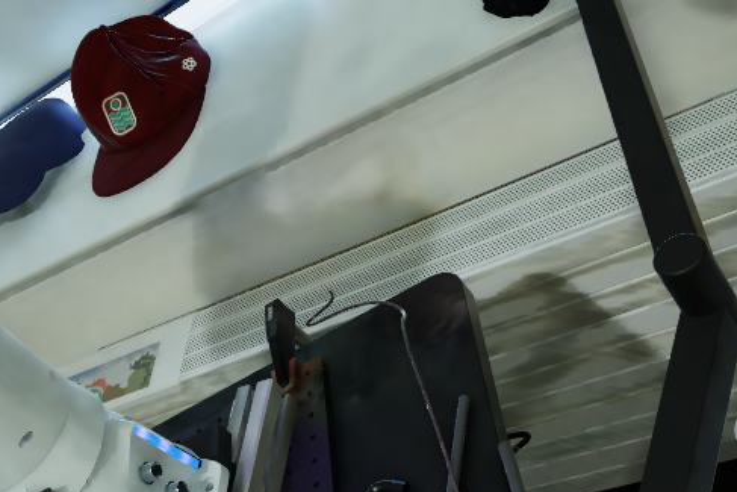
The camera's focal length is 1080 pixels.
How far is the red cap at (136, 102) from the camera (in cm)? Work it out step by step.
Physical span ≈ 16.8 cm
Opposite edges: (80, 115), (205, 88)
Span in the image = sqrt((205 - 80)^2 + (115 - 88)^2) = 128 px
Distance from the camera = focal length * physical span / span in the image = 1080 * 16.8 / 128 = 141.8 cm
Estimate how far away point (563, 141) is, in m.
1.155
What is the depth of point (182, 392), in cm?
137.6
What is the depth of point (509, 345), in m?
1.227
